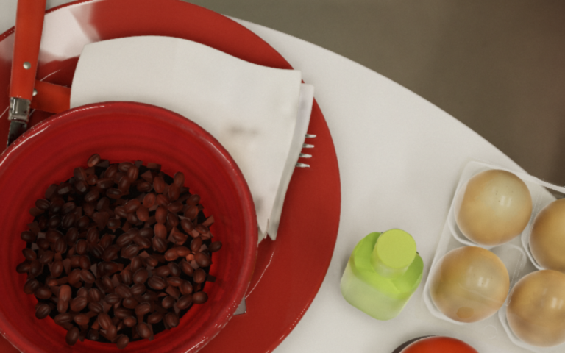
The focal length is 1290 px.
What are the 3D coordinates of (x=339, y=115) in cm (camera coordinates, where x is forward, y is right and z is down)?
(81.7, 3.6, -3.9)

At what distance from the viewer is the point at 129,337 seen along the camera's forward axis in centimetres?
74.6

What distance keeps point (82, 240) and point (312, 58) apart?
0.627ft

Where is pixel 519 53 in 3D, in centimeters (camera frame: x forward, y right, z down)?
(163.0, 29.8, -15.5)

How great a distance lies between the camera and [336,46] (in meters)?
1.623

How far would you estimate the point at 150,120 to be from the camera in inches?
29.76

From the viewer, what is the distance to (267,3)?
5.368 ft

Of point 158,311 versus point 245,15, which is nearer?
point 158,311

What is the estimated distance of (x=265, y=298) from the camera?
30.11 inches

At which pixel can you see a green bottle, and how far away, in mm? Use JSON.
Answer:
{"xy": [384, 259], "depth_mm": 671}

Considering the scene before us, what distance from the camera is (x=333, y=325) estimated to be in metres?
0.779

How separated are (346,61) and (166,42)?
120 mm

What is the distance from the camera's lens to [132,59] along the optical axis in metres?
0.782

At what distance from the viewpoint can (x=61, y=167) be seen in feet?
2.539

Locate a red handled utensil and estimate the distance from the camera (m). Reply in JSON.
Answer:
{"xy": [28, 57], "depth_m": 0.780}

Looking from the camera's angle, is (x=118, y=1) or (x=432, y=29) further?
(x=432, y=29)

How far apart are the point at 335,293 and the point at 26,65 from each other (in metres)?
0.232

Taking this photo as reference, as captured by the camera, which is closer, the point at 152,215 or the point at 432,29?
the point at 152,215

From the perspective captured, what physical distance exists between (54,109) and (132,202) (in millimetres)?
80
